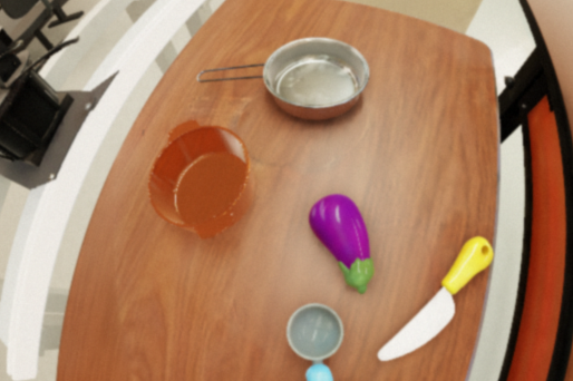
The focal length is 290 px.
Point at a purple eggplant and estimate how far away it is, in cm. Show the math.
Location: (336, 211)
Edge pixels: (321, 198), (372, 277)
Size in pixels = √((372 − 321)² + (277 − 198)²) = 94 px
True size ≈ 7.0 cm
Distance = focal length × true size / size in pixels = 290 × 7.0 / 94 = 21.6 cm
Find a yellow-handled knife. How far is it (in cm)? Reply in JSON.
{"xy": [483, 254], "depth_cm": 21.5}
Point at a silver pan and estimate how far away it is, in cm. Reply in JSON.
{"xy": [316, 87], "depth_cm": 26.4}
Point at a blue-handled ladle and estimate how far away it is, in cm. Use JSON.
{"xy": [314, 332], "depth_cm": 19.1}
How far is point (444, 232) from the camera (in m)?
0.23
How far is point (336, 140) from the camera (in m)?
0.25
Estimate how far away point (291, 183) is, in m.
0.24
